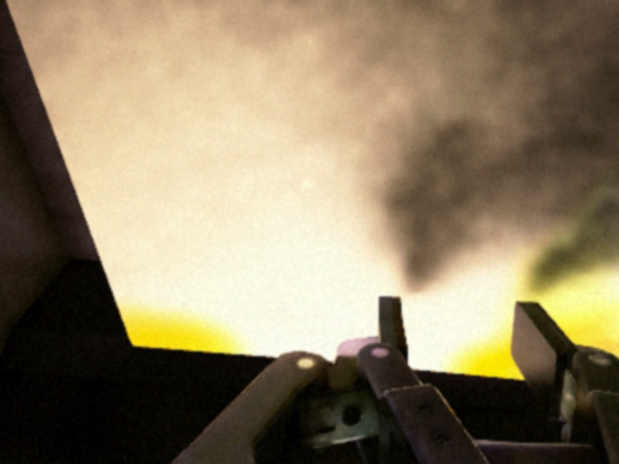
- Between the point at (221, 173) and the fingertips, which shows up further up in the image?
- The point at (221, 173) is further up in the image.
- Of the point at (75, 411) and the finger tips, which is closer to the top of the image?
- The finger tips are nearer the top of the image than the point at (75, 411).
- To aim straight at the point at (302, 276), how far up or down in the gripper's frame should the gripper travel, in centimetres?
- Shift 1.0 centimetres up to line up.
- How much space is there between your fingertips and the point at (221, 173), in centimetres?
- The fingertips are 9.8 centimetres from the point at (221, 173).
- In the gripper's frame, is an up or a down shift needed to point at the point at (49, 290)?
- For pointing at the point at (49, 290), the required vertical shift in gripper coordinates is down.
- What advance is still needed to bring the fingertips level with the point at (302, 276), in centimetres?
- About 2.1 centimetres along the axis.
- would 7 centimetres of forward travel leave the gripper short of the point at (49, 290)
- yes
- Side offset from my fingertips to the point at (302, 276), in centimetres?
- My estimate is 5.7 centimetres to the left.
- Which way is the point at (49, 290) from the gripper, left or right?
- Confirmed: left.
